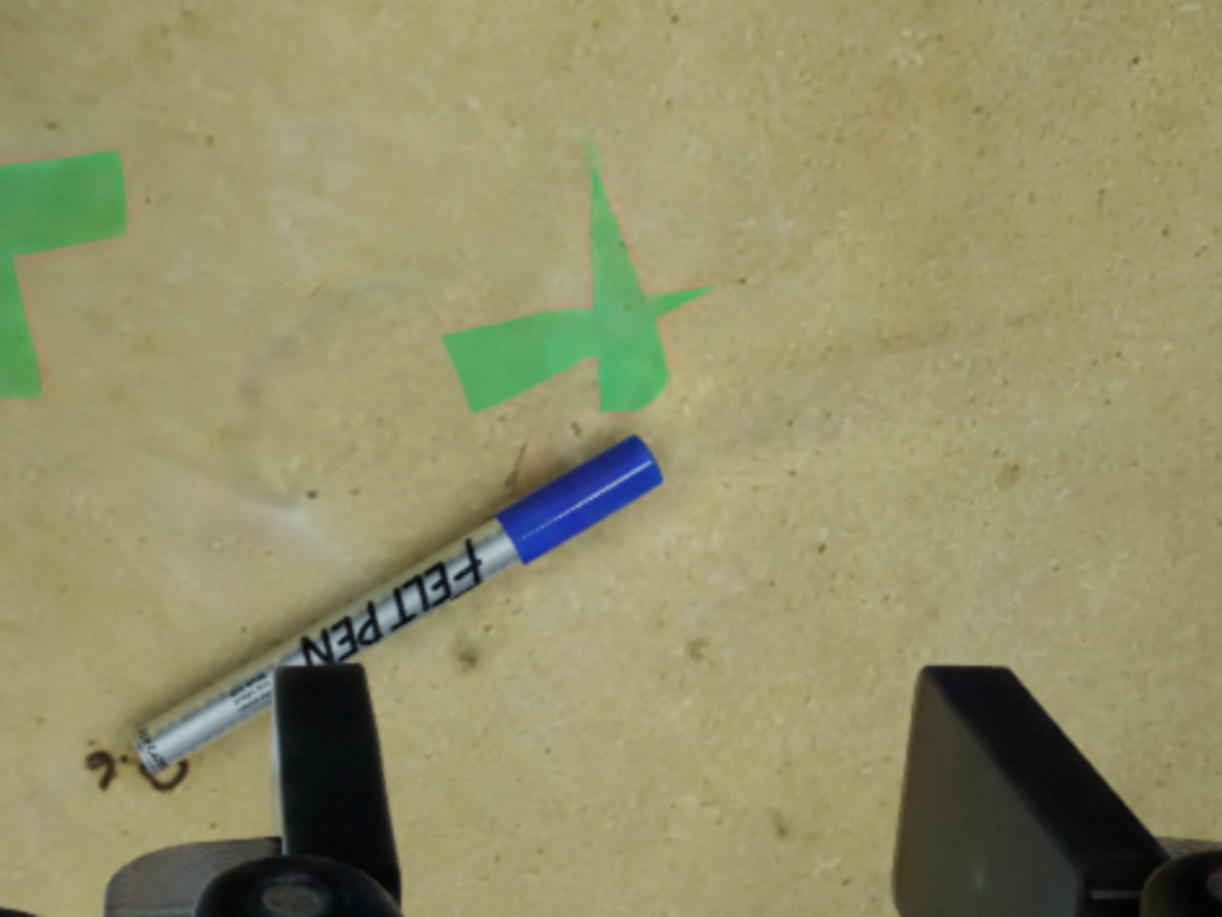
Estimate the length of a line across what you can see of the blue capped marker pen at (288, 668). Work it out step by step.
Actual span ≈ 11.8 cm
Opposite edges: (138, 756), (509, 539)
Apparent span = √((509 − 138)² + (756 − 539)²) = 430 px
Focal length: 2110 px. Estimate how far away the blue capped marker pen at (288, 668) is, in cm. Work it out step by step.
Distance = focal length × actual span / apparent span = 2110 × 11.8 / 430 = 57.9 cm
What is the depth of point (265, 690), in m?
0.580
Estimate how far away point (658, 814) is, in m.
0.646
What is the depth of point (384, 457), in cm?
57.4
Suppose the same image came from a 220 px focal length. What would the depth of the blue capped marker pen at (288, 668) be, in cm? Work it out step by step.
Distance = focal length × actual span / apparent span = 220 × 11.8 / 430 = 6.0 cm
